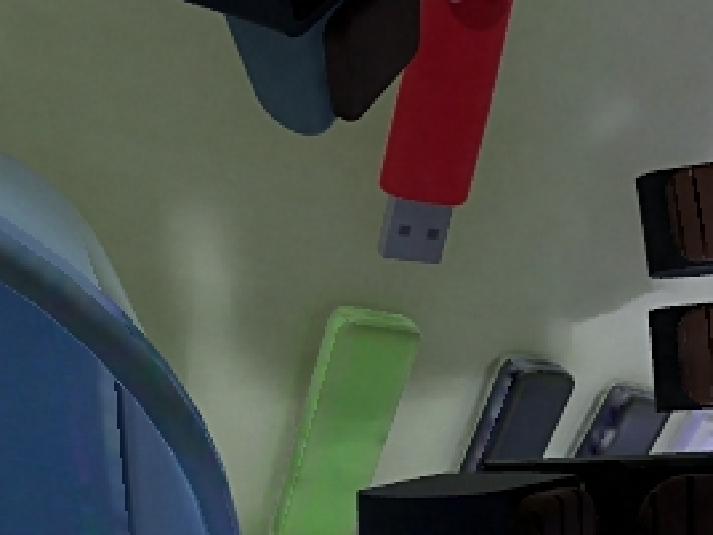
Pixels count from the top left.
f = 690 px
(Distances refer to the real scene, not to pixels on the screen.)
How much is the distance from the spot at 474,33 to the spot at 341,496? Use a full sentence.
The real-world distance between the spot at 474,33 and the spot at 341,496 is approximately 9.9 centimetres.

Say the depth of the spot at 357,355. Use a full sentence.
The spot at 357,355 is at a depth of 13.4 centimetres.

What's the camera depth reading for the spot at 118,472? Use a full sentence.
The spot at 118,472 has a depth from the camera of 13.2 centimetres.

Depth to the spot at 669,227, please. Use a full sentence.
The depth of the spot at 669,227 is 12.0 centimetres.

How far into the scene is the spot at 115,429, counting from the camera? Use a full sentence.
The z-distance from the camera to the spot at 115,429 is 12.8 centimetres.

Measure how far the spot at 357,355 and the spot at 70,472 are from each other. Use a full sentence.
Going straight from the spot at 357,355 to the spot at 70,472 covers 6.4 centimetres.

